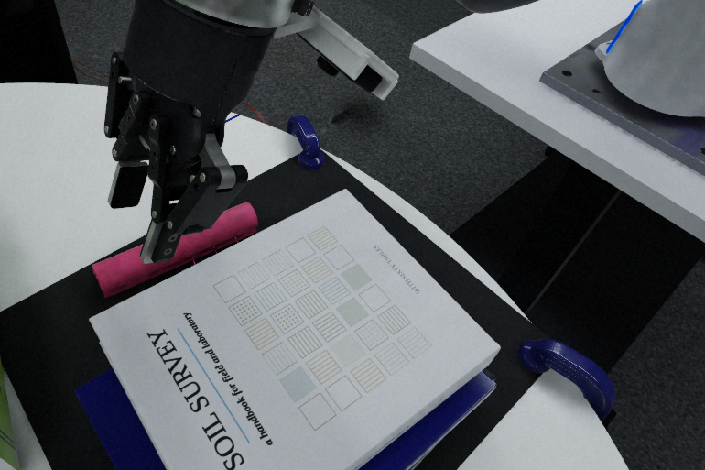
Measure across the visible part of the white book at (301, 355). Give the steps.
Physical size: about 23.5 cm
Opposite edges: (147, 434), (440, 285)
Apparent size = sqrt((440 - 147)^2 + (434 - 285)^2) = 329 px
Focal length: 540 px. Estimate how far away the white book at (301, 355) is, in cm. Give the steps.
Distance from the camera = focal length * physical size / apparent size = 540 * 23.5 / 329 = 38.6 cm
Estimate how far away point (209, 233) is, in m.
0.552
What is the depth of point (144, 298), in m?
0.397
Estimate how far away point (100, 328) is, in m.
0.379
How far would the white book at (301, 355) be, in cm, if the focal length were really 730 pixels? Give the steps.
Distance from the camera = focal length * physical size / apparent size = 730 * 23.5 / 329 = 52.1 cm
